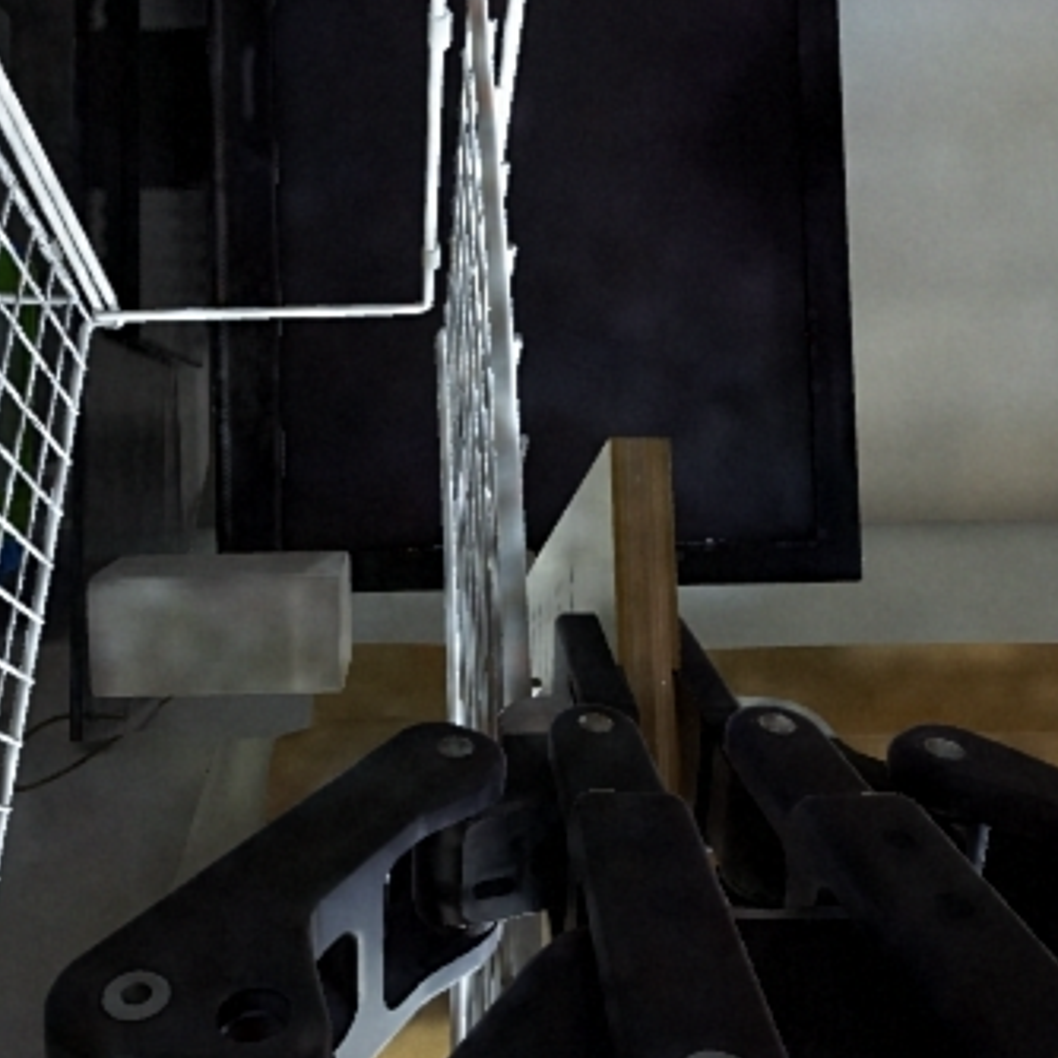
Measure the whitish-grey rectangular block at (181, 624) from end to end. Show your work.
Real span: about 20.9 cm
Edge pixels: (89, 626), (351, 621)
Span in the image = sqrt((351 - 89)^2 + (626 - 621)^2) = 262 px
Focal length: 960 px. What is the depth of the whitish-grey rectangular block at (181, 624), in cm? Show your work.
Distance = focal length * real span / span in the image = 960 * 20.9 / 262 = 76.6 cm
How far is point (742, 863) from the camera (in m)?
0.121
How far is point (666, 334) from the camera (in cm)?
93.2
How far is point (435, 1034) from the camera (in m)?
0.450
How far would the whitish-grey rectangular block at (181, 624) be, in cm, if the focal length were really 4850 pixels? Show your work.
Distance = focal length * real span / span in the image = 4850 * 20.9 / 262 = 386.9 cm
